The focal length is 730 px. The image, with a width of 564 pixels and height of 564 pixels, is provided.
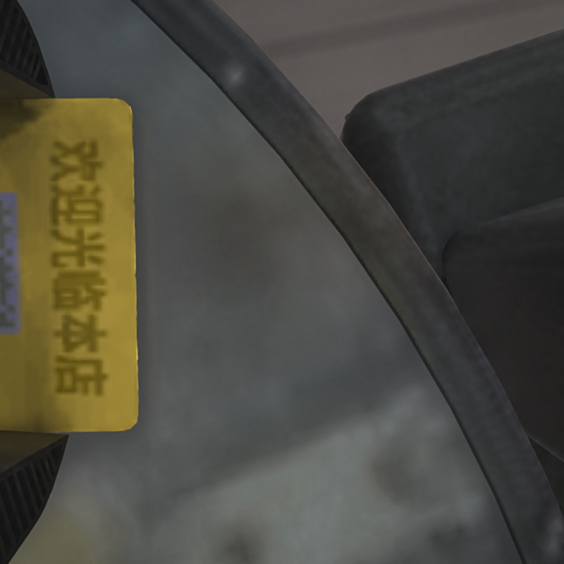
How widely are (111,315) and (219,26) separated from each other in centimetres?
7.2

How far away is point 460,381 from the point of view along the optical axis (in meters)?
0.173

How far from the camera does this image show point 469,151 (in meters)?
0.657

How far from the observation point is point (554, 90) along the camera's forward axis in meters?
0.655

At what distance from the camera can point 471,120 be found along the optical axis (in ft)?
2.155

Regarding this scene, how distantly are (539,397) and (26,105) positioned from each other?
1.306 feet

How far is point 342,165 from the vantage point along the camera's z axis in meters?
0.173

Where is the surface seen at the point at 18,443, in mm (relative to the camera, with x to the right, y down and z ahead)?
(-58, 36, 160)

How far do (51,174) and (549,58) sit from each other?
597mm

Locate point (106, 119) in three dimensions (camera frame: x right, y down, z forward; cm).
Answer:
(-4.0, -3.7, 17.0)

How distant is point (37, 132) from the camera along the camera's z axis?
17.0 cm

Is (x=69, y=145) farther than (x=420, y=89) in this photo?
No

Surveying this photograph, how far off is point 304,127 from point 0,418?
99 millimetres

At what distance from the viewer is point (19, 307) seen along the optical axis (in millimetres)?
170

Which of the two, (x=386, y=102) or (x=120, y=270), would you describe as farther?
(x=386, y=102)

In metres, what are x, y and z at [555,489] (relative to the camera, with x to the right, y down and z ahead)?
(0.250, 0.190, 0.662)

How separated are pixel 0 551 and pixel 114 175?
84 millimetres

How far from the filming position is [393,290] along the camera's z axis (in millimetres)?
173

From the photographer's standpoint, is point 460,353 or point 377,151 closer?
point 460,353

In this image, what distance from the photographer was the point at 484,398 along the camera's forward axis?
0.173m
